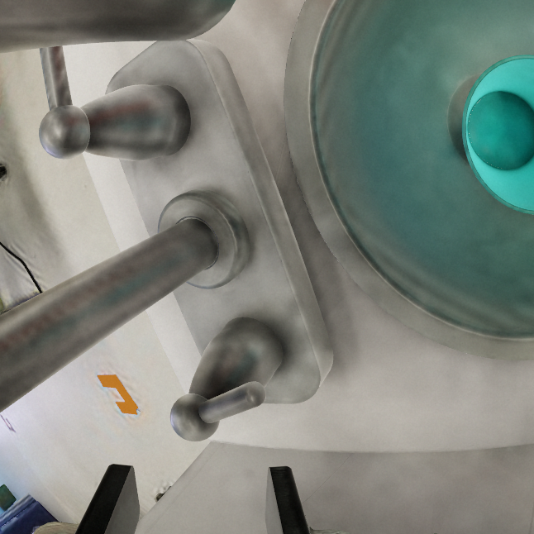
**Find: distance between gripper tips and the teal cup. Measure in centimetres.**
Roughly 18.8 centimeters

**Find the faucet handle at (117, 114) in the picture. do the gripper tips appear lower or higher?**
Lower

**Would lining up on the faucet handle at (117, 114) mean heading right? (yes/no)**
No

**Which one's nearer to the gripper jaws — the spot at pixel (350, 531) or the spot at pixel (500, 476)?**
The spot at pixel (350, 531)

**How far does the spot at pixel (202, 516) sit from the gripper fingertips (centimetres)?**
Roughly 8.0 centimeters

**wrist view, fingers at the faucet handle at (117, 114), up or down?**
Up

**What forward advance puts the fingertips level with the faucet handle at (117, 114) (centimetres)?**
Roughly 1.8 centimeters

